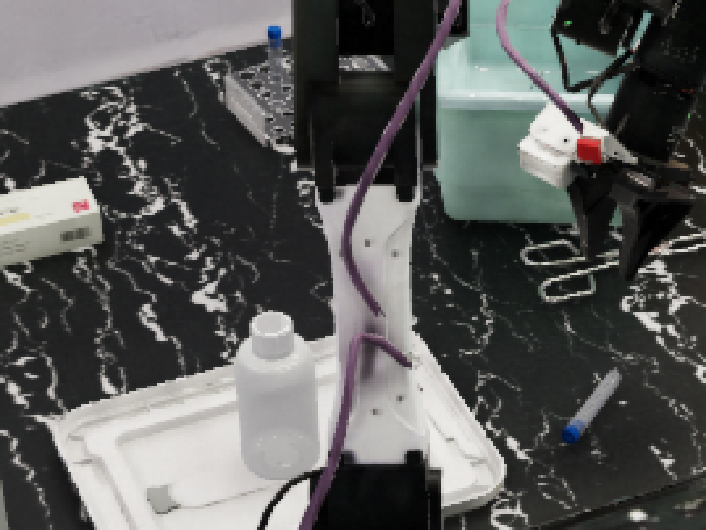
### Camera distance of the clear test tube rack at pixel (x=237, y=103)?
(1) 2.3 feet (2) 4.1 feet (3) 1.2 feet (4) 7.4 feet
4

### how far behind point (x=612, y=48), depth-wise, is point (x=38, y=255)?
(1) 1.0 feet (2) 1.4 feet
1

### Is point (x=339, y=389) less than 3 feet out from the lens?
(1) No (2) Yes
1

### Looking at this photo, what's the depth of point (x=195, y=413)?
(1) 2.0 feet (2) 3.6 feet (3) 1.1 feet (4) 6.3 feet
4

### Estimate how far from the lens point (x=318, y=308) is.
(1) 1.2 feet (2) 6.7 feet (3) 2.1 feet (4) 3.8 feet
2

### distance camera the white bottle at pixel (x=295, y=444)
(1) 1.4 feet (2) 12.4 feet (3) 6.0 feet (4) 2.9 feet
3

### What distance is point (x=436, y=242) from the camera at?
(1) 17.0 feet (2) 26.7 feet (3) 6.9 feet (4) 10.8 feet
3

